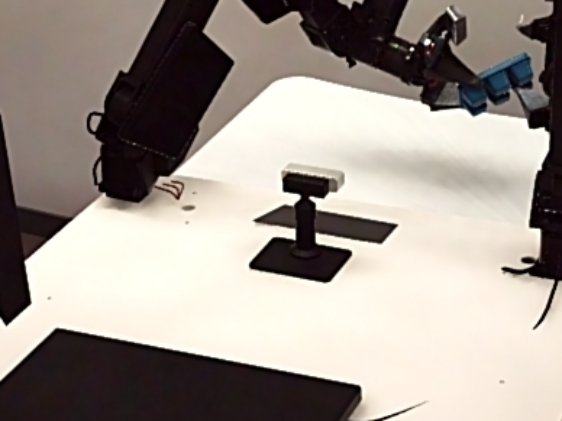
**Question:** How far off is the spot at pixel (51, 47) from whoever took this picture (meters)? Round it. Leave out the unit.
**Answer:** 3.5

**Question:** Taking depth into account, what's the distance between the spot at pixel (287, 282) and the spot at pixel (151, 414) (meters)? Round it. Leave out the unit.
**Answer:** 0.3

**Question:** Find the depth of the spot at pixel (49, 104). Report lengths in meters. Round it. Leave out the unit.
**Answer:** 3.6

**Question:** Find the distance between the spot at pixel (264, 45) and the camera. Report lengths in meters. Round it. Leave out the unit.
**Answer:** 3.3

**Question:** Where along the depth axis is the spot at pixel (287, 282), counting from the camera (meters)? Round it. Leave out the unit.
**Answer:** 2.2

